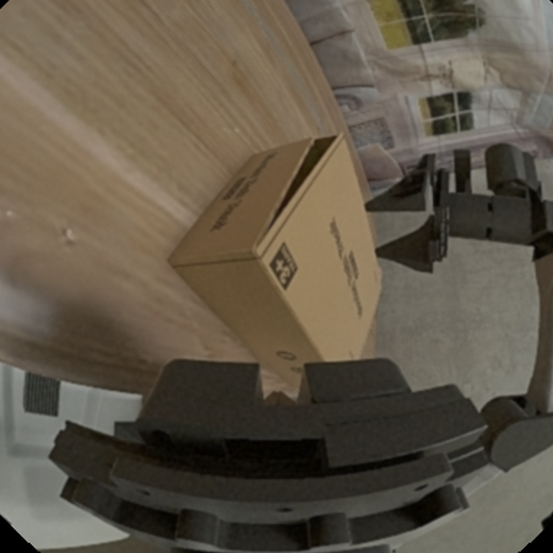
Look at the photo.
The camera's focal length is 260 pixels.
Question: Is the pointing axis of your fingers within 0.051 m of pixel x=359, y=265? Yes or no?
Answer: No

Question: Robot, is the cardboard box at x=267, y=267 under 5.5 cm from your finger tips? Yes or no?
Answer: No

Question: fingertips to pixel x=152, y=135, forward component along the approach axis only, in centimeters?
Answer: 5.0

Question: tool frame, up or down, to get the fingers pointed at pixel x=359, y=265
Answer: up

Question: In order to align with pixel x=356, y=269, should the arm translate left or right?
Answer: right

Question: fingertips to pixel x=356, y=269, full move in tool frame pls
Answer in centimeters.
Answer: right 7.2, up 4.3, forward 9.9

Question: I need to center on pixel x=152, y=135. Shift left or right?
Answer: left

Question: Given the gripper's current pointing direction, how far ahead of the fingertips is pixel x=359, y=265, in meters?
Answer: 0.106

